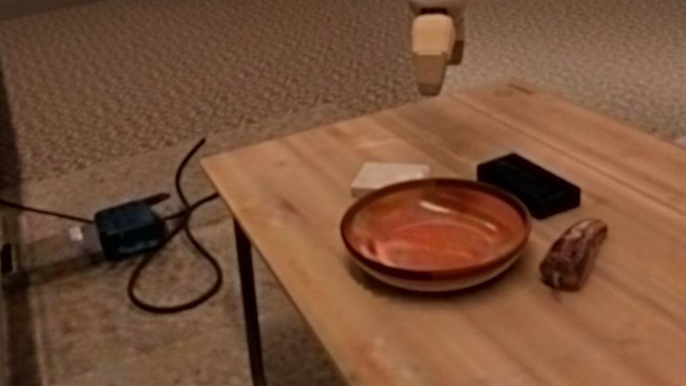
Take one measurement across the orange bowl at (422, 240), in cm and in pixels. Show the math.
Physical span: about 20.4 cm
Edges: (340, 234), (530, 234)
Span in the image = 530 - 340 = 190 px
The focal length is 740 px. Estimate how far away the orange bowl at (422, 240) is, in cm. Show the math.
Distance from the camera = focal length * physical span / span in the image = 740 * 20.4 / 190 = 79.5 cm
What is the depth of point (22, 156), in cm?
250.9
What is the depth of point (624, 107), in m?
2.284
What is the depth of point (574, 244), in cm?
76.0
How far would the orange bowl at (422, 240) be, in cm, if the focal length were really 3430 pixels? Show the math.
Distance from the camera = focal length * physical span / span in the image = 3430 * 20.4 / 190 = 368.3 cm
